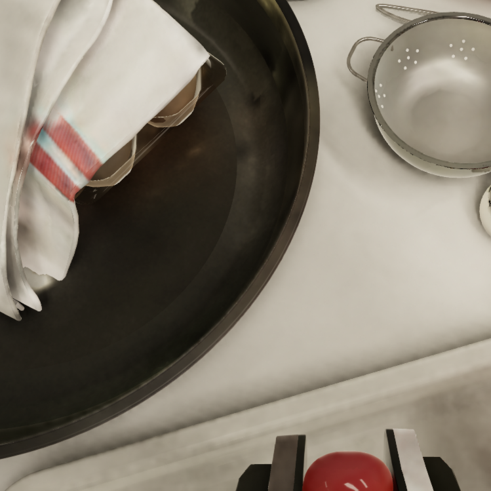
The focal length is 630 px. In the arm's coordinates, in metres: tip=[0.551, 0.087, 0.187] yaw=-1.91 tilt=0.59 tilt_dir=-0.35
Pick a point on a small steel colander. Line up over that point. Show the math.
Small steel colander: at (439, 115)
Going straight down, the gripper lands at: (333, 473)
Error right in the picture ≈ 0.061 m
Error up in the picture ≈ 0.191 m
Picture right, in the arm's axes = (cos(yaw), sin(yaw)) = (cos(-1.91), sin(-1.91)) = (-0.333, -0.943)
Picture up, in the arm's axes = (-sin(yaw), cos(yaw)) = (0.943, -0.333)
Move = error right · picture right + error up · picture up = 0.061 · (-0.333, -0.943) + 0.191 · (0.943, -0.333) = (0.160, -0.121) m
Goal = tip + move = (0.551, 0.087) + (0.160, -0.121) = (0.711, -0.034) m
Length of the move = √(0.160² + (-0.121)²) = 0.201 m
Lined up before the move (within 0.02 m)? 0.201 ≥ 0.02, so no
